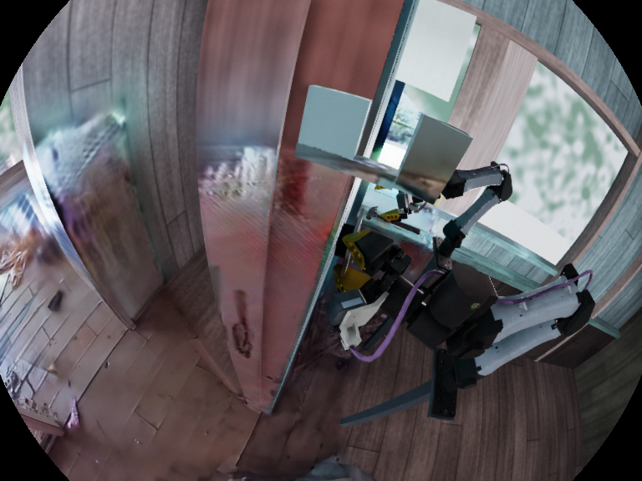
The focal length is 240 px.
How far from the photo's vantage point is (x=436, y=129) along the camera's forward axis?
10.5 centimetres

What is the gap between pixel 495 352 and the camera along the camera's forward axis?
1.198ft

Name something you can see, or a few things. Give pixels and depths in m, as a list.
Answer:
- flat rectangular panel [432, 148]: 0.114 m

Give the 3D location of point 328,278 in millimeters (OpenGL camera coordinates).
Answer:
(54, -261, -1630)

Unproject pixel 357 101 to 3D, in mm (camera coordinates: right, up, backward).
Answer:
(21, 80, -121)

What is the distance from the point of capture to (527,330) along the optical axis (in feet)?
1.06

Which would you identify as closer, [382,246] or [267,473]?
[382,246]

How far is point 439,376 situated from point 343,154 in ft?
2.02

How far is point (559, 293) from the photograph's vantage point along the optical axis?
238 mm

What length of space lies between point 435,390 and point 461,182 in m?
0.60

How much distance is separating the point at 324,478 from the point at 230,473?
0.50 metres

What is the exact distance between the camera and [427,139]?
112mm

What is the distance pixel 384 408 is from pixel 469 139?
0.94m

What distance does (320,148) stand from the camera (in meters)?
0.15

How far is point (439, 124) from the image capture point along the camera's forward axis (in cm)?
10.3

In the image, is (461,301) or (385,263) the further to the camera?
(385,263)

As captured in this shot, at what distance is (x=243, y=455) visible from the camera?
0.87m

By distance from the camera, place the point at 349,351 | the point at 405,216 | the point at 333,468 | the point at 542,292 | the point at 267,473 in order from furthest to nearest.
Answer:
the point at 349,351
the point at 333,468
the point at 267,473
the point at 405,216
the point at 542,292
